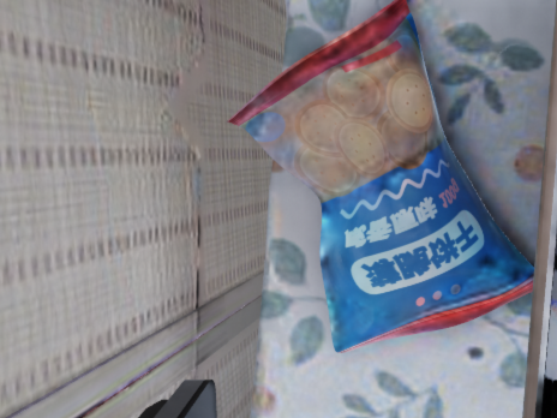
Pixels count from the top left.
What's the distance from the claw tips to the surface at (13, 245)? About 27.5 centimetres.
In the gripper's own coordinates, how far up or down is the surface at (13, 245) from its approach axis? 1.2 centimetres up.
